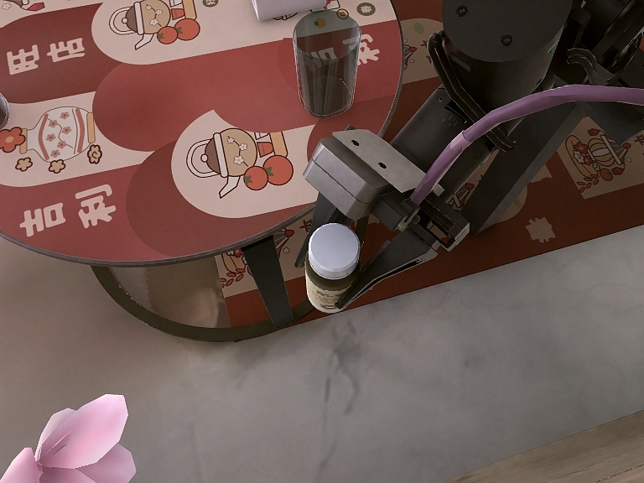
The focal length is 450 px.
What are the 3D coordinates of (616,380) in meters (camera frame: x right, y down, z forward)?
(0.555, 0.261, 0.840)

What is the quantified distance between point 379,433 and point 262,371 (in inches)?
9.34

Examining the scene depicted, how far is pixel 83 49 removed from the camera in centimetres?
55.3

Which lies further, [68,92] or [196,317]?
[196,317]

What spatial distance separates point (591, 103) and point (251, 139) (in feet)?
1.306

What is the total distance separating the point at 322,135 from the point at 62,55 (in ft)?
1.120

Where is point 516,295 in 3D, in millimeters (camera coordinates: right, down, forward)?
(390, 109, 896)

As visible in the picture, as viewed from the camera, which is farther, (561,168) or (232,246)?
(561,168)

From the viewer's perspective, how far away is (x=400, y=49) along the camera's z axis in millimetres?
555

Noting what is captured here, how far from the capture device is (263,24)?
571mm

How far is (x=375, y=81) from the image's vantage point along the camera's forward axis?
0.534 metres

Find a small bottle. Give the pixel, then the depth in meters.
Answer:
(341, 263), 0.274 meters

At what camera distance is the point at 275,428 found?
0.789 m

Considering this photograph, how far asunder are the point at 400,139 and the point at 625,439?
451mm

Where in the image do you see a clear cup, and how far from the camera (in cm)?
(328, 77), 44.9 cm

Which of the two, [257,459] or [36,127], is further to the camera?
[257,459]

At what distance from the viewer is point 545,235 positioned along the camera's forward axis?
0.943 metres

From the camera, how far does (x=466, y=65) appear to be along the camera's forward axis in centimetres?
21.9

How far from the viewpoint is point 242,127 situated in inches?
19.98
